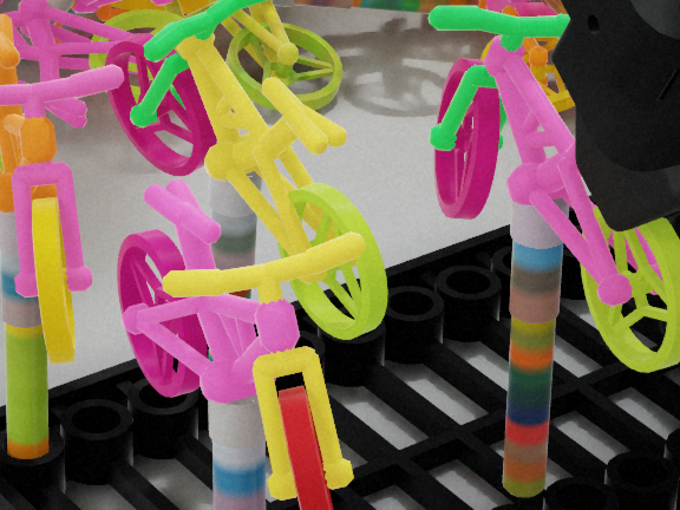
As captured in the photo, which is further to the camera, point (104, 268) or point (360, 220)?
point (104, 268)

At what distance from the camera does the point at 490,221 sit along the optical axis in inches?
23.04

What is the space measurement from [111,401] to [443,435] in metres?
0.063

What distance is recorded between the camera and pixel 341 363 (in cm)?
52.3

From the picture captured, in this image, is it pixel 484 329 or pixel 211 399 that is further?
pixel 484 329

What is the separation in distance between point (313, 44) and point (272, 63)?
14 mm

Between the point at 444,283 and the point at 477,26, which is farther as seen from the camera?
the point at 444,283

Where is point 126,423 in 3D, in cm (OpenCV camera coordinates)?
(-4.0, 3.1, 49.5)

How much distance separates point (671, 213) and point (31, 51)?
9.97 inches

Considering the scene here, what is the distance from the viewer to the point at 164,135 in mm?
615

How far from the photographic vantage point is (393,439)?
1.680 feet

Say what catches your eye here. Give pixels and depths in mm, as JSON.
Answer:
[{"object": "pink toy bicycle", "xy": [243, 390], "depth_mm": 412}, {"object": "yellow toy bicycle", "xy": [201, 71], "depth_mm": 475}]

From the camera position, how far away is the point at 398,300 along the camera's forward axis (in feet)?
1.766

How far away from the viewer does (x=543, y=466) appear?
465 mm

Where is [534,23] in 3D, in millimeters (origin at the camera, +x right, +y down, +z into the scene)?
(32, -38, 433)

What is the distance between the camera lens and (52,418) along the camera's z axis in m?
0.508

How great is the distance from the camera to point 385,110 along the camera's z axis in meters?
0.629
